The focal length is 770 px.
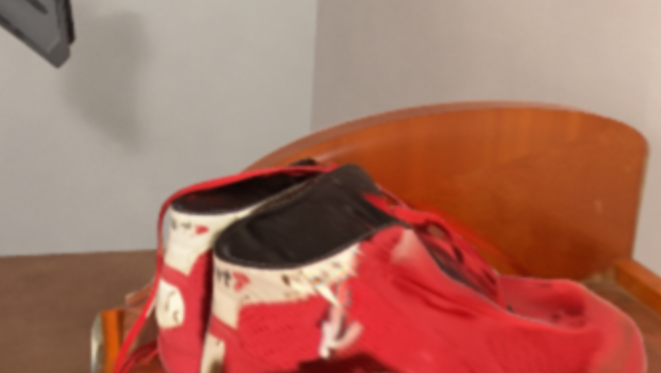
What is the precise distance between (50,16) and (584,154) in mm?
479

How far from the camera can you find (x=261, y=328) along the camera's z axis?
1.498 feet

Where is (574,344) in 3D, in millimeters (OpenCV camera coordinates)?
(150, 96, 481)

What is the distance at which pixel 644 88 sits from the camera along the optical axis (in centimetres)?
83.9

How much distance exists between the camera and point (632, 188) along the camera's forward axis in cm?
73.8

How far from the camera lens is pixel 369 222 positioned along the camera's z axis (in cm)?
51.8

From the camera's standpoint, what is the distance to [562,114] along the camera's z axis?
0.69 meters

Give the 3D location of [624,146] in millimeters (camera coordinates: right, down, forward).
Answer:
(276, -38, 721)

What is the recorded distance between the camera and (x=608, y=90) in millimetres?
902

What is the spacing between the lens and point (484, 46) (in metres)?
1.21

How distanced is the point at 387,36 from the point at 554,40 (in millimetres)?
694

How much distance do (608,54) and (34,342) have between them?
1496 mm

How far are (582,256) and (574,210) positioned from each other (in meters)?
0.05

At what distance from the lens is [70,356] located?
5.935 ft

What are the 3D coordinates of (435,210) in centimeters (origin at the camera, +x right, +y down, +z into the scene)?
(9.4, 2.1, 69.2)

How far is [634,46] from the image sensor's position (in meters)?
0.85
